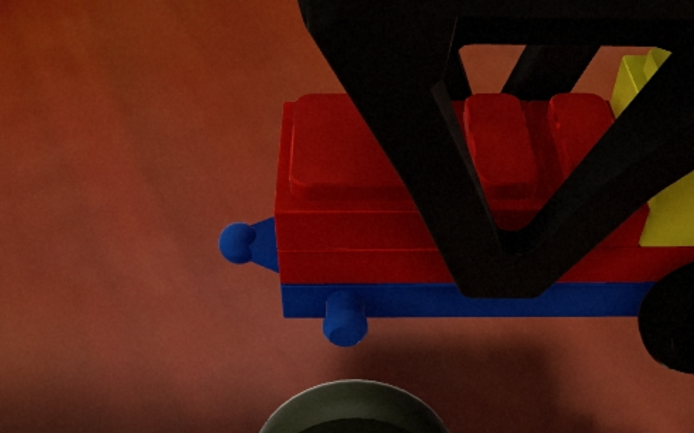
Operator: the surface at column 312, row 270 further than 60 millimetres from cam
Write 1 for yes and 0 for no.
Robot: 1
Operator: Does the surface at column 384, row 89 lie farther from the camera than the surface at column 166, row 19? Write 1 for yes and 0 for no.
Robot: 0
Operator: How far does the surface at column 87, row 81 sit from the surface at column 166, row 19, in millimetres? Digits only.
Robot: 59
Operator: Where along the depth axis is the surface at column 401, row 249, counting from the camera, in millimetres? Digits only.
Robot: 147
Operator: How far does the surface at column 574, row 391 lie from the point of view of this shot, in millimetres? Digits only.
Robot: 256
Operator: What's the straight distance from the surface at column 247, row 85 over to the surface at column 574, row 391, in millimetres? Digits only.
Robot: 196
